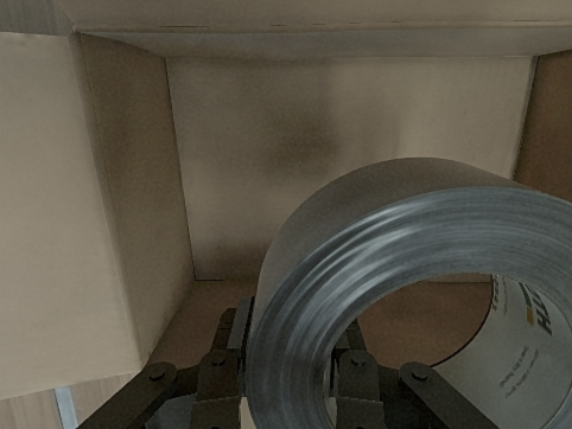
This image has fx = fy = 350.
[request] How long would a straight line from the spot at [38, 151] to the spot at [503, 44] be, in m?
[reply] 0.269 m.
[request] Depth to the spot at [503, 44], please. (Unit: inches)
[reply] 8.5 in.
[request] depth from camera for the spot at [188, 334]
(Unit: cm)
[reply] 26.9 cm.
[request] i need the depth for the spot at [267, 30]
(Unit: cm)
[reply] 16.5 cm.
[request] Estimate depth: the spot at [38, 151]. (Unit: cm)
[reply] 18.0 cm.
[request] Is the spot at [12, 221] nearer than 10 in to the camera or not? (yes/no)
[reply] Yes.
